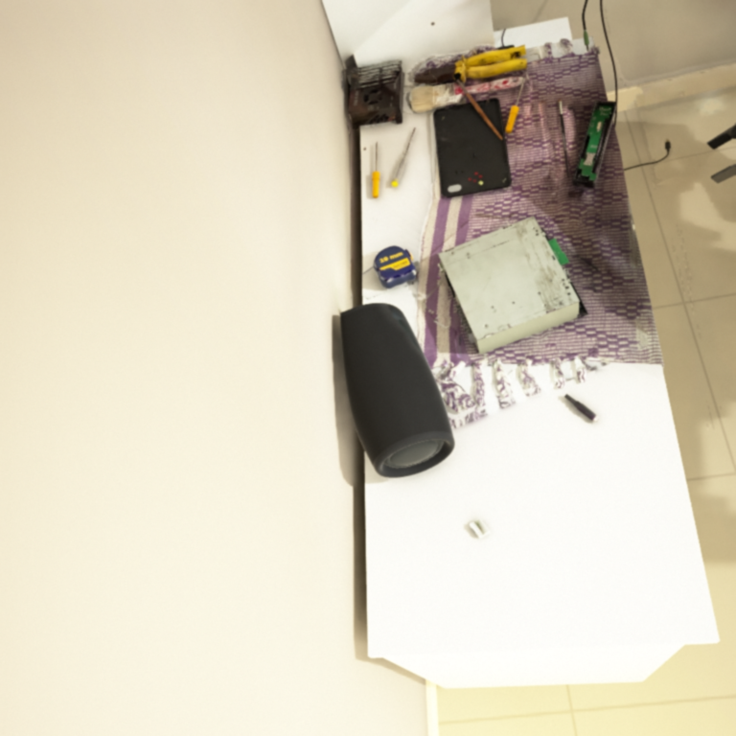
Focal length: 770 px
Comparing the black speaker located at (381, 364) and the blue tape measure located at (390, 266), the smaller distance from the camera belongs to the black speaker.
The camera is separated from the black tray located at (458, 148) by 1.37 meters.
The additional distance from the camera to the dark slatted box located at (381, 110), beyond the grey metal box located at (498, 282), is 0.24 meters.
